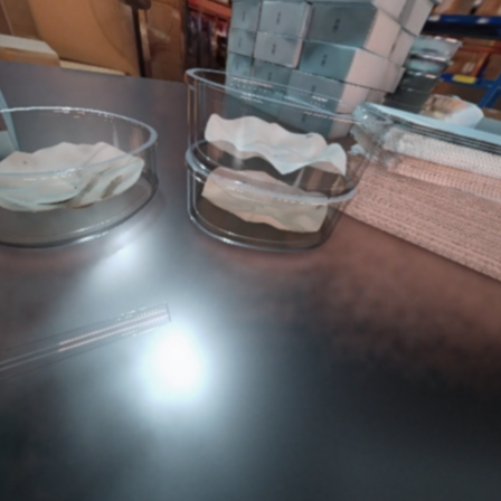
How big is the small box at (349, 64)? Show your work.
True span ≈ 21.5 cm
Endpoints: (303, 52), (382, 73)
Apparent span = √((382 − 303)² + (73 − 52)²) = 82 px
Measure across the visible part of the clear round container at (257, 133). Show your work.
True span ≈ 13.6 cm
Endpoints: (188, 116), (370, 161)
Apparent span = √((370 − 188)² + (161 − 116)²) = 187 px
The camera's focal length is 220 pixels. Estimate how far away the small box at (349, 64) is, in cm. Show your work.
Distance from the camera = focal length × true span ÷ apparent span = 220 × 21.5 ÷ 82 = 57.7 cm
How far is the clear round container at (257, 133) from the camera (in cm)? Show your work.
Distance from the camera = focal length × true span ÷ apparent span = 220 × 13.6 ÷ 187 = 16.0 cm
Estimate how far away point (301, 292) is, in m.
0.18
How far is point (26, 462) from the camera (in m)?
0.09
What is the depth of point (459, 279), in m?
0.24
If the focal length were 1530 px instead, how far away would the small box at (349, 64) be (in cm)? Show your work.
Distance from the camera = focal length × true span ÷ apparent span = 1530 × 21.5 ÷ 82 = 401.2 cm
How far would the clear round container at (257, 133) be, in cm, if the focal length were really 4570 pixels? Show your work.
Distance from the camera = focal length × true span ÷ apparent span = 4570 × 13.6 ÷ 187 = 332.4 cm
